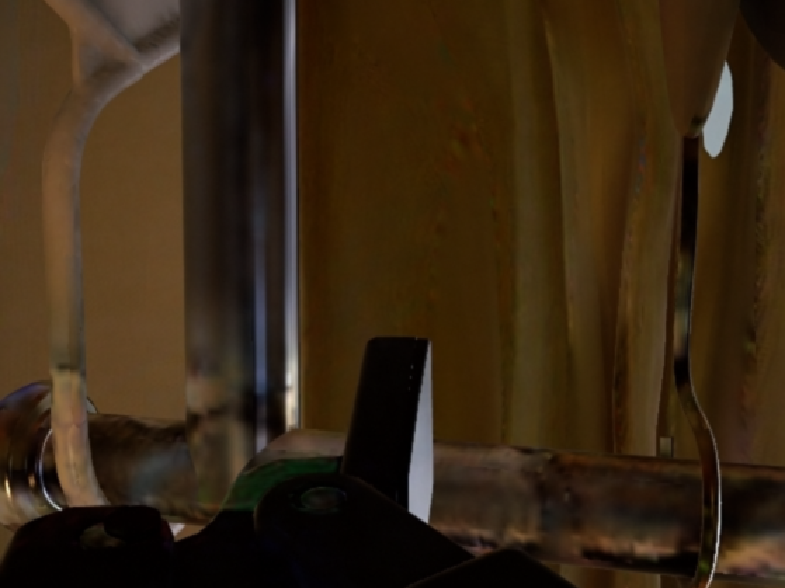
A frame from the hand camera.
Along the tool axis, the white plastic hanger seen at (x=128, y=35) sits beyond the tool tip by 4.2 in.
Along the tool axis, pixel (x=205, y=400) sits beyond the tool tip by 2.7 in.
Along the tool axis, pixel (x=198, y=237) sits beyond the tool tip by 3.2 in.
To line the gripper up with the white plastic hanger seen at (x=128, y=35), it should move 4.3 in to the left and 1.1 in up.
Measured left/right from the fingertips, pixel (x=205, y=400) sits 3.7 in to the left.
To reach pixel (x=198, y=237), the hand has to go left.
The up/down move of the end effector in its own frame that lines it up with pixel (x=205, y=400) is 1.5 in down.
